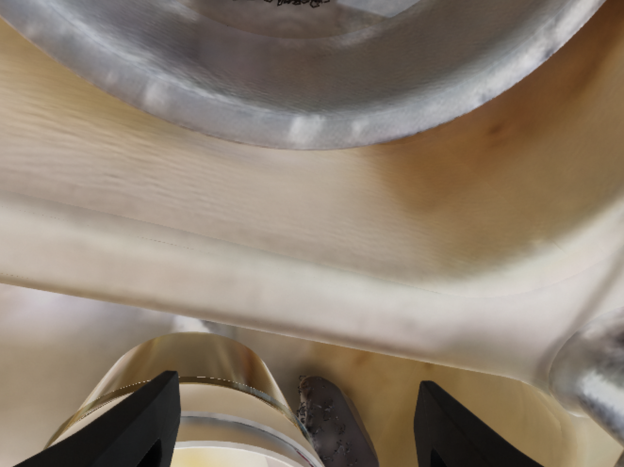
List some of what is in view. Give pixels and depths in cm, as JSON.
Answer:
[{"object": "beige bowl", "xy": [200, 403], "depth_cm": 21.4}]

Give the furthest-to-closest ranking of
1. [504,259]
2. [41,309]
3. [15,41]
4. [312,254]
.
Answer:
[41,309]
[15,41]
[504,259]
[312,254]

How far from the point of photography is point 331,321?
0.494ft

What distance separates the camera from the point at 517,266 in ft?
0.550

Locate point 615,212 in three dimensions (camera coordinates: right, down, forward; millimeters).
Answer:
(105, -7, 165)

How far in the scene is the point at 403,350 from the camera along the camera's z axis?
0.528ft

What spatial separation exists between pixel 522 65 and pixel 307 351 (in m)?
0.217

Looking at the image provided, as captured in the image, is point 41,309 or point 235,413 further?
point 41,309

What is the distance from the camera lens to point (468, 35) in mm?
193

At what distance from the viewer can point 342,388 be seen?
34.0 centimetres

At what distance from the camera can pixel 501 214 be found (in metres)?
0.193

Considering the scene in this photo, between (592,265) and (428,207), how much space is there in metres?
0.065

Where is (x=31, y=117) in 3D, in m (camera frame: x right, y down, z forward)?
(-0.089, -0.037, 0.152)

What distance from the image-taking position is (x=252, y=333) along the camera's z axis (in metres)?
0.307

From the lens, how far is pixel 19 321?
27.6 centimetres

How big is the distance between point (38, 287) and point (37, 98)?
0.250 ft

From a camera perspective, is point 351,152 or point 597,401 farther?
point 351,152

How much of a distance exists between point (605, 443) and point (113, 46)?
0.245 meters
